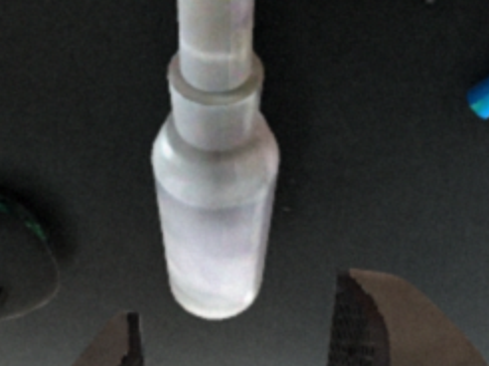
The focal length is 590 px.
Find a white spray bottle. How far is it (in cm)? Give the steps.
Location: (217, 174)
Endpoints: (159, 132), (272, 132)
Size in the image = 272 − 159 = 113 px
Actual size ≈ 2.6 cm
Depth = focal length × actual size ÷ size in the image = 590 × 2.6 ÷ 113 = 13.6 cm
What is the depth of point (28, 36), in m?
0.131
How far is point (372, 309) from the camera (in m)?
0.093
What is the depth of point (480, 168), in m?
0.168
